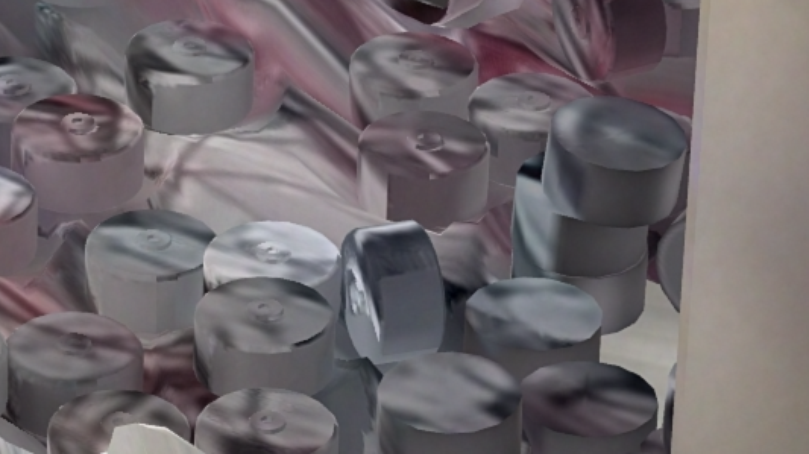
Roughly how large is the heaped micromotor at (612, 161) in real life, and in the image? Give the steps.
True size ≈ 2.4 cm
Endpoints: (546, 150), (681, 173)
Apparent size = √((681 − 546)² + (173 − 150)²) = 137 px
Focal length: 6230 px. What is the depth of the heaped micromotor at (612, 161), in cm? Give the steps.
Distance from the camera = focal length × true size / apparent size = 6230 × 2.4 / 137 = 109.1 cm
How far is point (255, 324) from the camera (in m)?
1.058
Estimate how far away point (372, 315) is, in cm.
108.1
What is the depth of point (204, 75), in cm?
114.5
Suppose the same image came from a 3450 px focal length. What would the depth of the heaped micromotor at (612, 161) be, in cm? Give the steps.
Distance from the camera = focal length × true size / apparent size = 3450 × 2.4 / 137 = 60.4 cm
